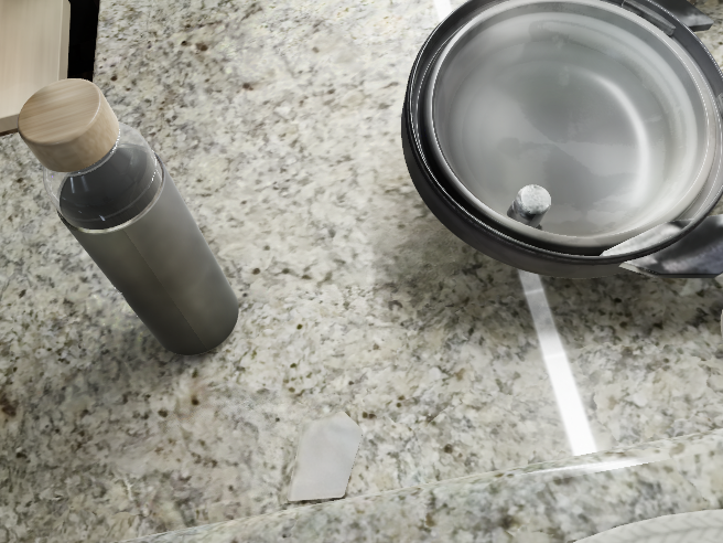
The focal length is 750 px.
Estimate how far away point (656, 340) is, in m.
0.524
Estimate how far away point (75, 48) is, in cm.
201.6
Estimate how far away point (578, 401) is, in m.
0.513
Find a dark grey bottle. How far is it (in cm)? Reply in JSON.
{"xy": [173, 281], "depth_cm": 50.3}
